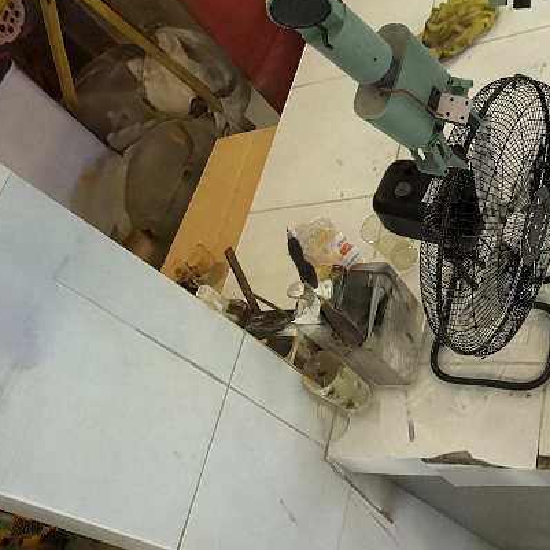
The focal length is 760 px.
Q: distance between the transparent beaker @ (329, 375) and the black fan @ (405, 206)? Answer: 0.42 m
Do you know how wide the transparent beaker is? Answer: 0.07 m
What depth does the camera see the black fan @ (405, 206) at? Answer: 1.13 m
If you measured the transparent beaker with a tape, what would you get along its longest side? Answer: 0.14 m
